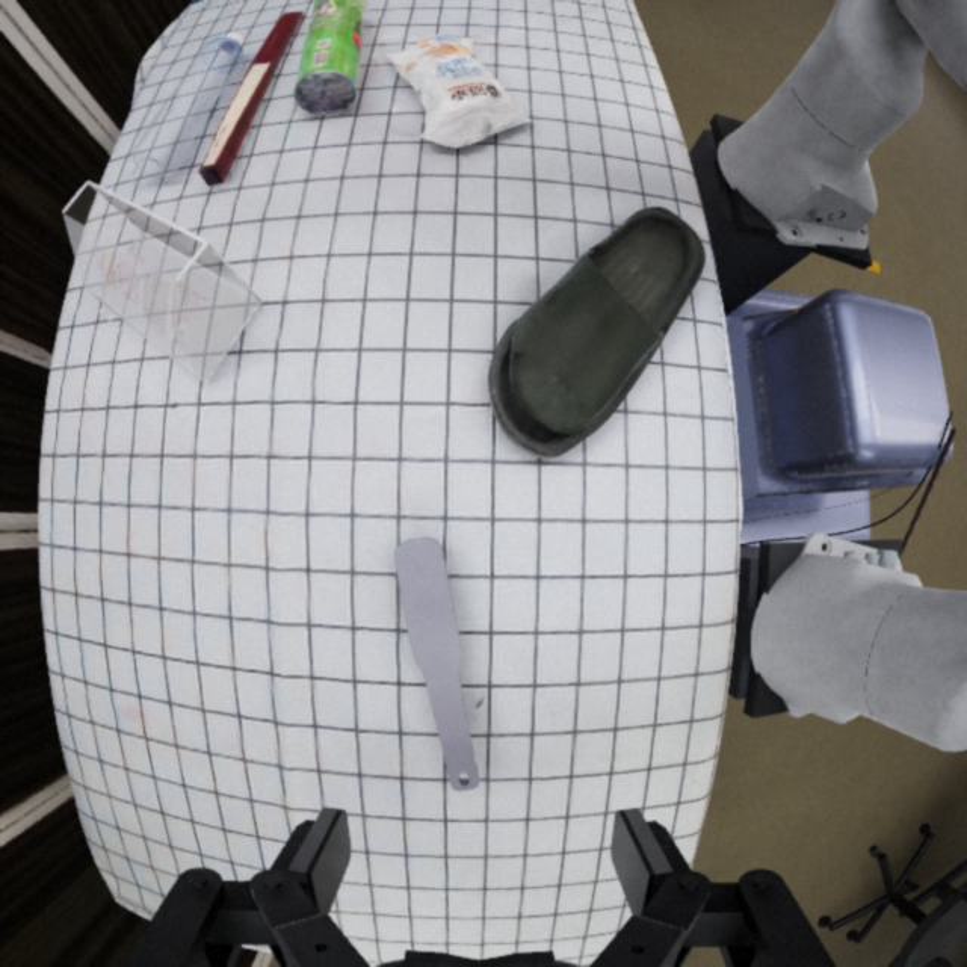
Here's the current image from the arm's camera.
Distance from the fingertips to the clear plastic holder at 213,299: 39.7 centimeters.
To line the gripper up with the slipper at 585,351, it should move 7.7 centimeters to the right and 22.7 centimeters up.
In the pointing direction, the distance still to close between the jaws and the slipper at 585,351 is 20.6 centimeters.
